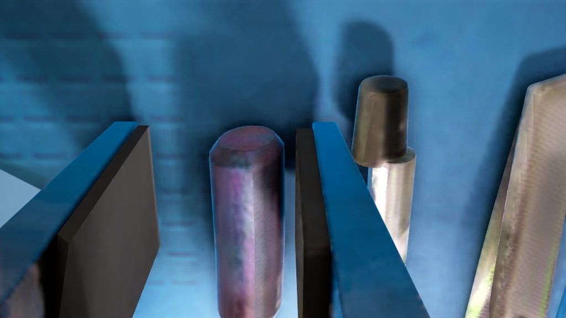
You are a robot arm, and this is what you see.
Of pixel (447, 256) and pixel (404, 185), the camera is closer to pixel (404, 185).
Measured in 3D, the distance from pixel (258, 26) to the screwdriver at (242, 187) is 1.1in.
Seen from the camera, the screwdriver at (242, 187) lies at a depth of 3.8in.
